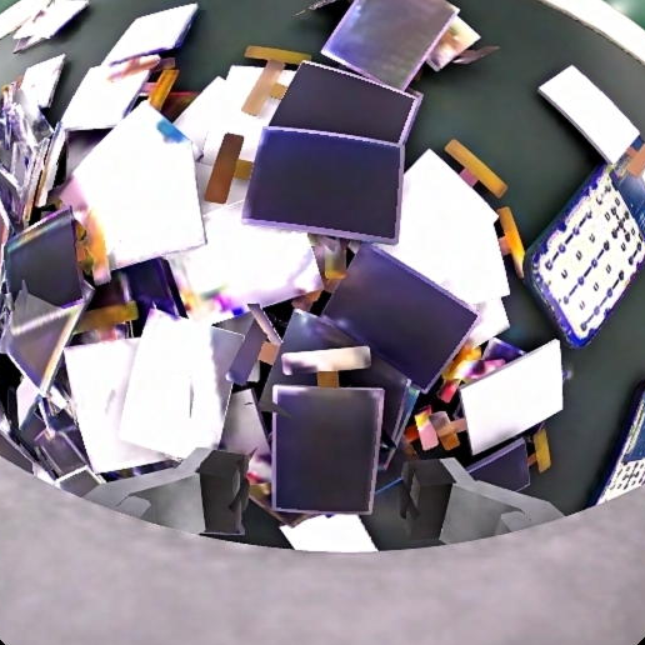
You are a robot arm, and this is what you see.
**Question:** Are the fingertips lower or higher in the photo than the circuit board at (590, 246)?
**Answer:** lower

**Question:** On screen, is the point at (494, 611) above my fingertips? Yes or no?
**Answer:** no

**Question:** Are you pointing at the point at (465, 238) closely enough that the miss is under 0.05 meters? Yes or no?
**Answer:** no

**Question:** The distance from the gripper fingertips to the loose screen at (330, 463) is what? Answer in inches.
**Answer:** 0.4 inches

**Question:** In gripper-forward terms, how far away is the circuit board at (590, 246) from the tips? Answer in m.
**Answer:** 0.013 meters

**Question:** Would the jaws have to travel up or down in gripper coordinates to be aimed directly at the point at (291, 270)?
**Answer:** up

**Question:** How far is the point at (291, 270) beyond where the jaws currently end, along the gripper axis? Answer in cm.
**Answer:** 1.4 centimeters

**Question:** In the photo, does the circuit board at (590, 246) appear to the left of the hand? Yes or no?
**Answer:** no

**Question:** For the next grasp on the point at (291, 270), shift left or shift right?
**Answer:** left

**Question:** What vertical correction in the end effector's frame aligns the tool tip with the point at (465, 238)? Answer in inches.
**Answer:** up by 2.9 inches

